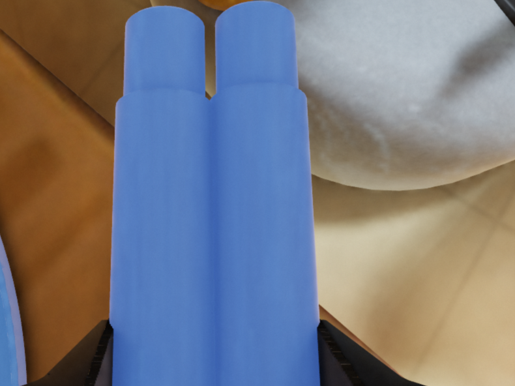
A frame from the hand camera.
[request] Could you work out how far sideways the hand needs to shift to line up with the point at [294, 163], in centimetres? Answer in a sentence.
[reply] To line the gripper up with the point at [294, 163], it needs to move 1.6 centimetres right.
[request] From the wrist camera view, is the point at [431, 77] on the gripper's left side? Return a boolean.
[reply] False
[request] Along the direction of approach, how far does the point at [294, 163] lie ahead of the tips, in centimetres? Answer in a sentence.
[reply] The forward distance from the fingertips along the tool axis to the point at [294, 163] is 0.6 centimetres.
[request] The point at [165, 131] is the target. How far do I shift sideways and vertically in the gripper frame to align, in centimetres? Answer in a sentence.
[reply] To center the point at [165, 131] on the tool axis, the gripper moves 0.9 centimetres left and 4.0 centimetres up.
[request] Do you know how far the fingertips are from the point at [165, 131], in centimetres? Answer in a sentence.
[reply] The point at [165, 131] lies roughly 4.1 centimetres from the fingertips.
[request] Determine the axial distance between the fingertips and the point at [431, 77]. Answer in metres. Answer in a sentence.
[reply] Only counting the approach direction, the point at [431, 77] is forward of the fingertip plane by 0.365 metres.
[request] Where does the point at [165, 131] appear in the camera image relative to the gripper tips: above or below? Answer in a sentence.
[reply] In the camera image, the point at [165, 131] is above the gripper tips.
